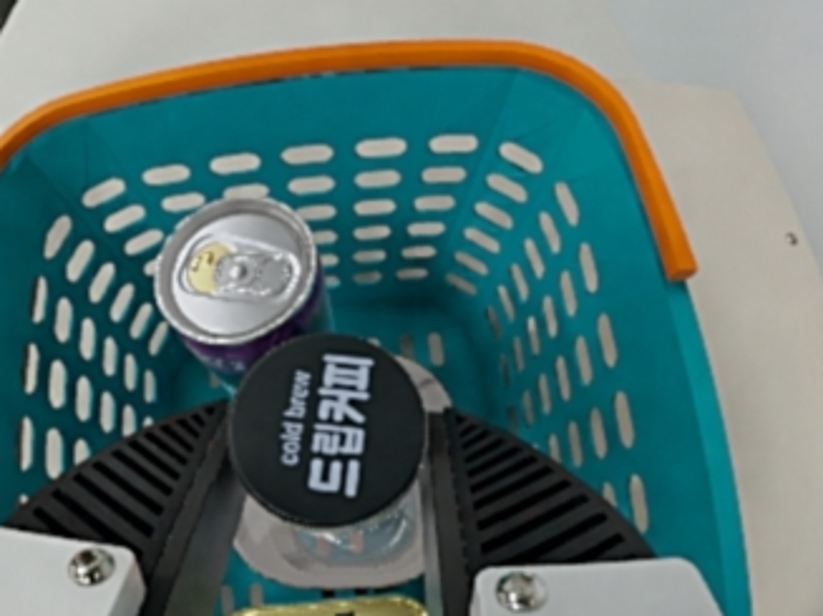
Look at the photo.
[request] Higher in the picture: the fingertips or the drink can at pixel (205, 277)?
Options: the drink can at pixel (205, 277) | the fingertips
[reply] the drink can at pixel (205, 277)
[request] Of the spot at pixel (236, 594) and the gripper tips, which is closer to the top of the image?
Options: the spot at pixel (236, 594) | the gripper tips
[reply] the gripper tips
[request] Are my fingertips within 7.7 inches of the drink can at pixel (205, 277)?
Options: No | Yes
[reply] Yes
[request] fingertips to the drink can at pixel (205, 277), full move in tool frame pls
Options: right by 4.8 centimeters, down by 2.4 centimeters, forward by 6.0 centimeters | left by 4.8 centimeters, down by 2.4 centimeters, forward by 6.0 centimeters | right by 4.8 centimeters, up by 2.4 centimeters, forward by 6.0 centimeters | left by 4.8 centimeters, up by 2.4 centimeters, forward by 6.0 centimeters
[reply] left by 4.8 centimeters, up by 2.4 centimeters, forward by 6.0 centimeters
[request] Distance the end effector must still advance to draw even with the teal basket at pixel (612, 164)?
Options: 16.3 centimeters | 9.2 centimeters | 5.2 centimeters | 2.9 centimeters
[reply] 9.2 centimeters
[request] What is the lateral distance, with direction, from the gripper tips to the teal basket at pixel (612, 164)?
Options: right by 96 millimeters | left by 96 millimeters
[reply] right by 96 millimeters
